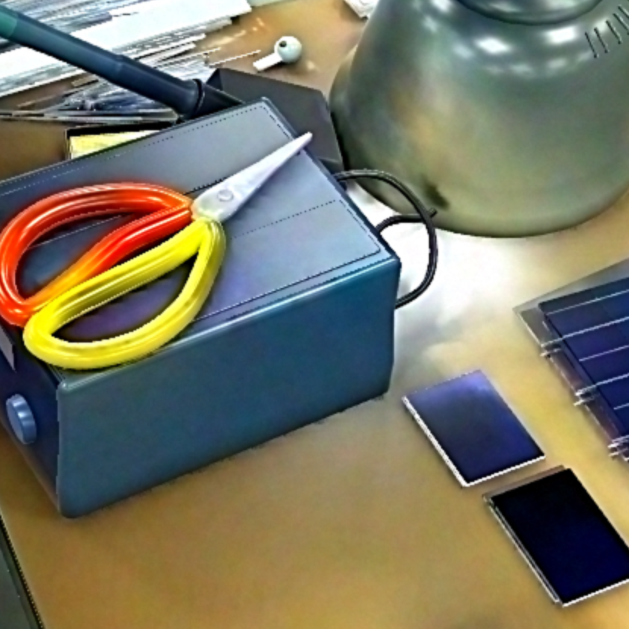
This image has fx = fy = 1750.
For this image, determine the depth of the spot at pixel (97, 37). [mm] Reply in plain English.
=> The camera is 1111 mm from the spot at pixel (97, 37).
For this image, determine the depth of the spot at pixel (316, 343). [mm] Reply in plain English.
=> The camera is 879 mm from the spot at pixel (316, 343).
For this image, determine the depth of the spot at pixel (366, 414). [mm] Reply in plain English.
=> The camera is 932 mm from the spot at pixel (366, 414).
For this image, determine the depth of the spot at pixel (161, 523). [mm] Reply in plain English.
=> The camera is 874 mm from the spot at pixel (161, 523).
